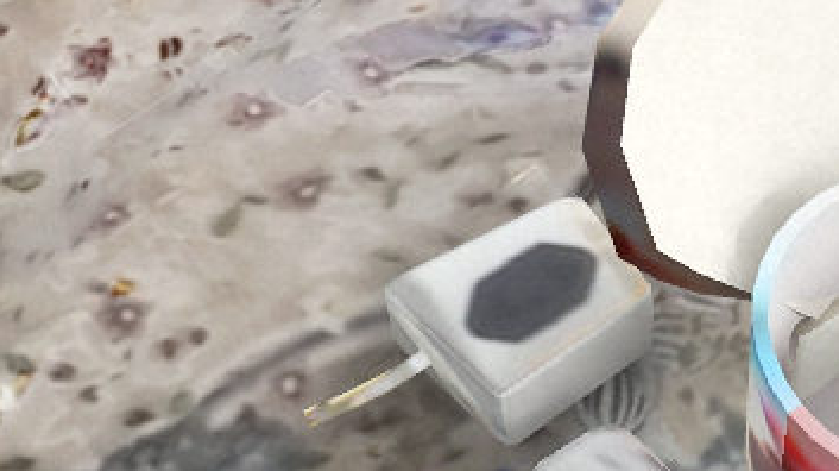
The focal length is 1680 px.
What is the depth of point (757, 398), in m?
0.293
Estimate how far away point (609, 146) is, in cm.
27.5
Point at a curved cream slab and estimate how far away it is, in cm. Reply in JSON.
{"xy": [678, 136], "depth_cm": 28.6}
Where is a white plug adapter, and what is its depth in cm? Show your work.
Pixel: (581, 319)
Endpoints: (416, 266), (533, 432)
Size in the image = √((533 − 416)² + (432 − 266)²) = 203 px
Actual size ≈ 4.6 cm
Distance = focal length × actual size ÷ size in the image = 1680 × 4.6 ÷ 203 = 38.1 cm
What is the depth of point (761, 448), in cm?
30.3
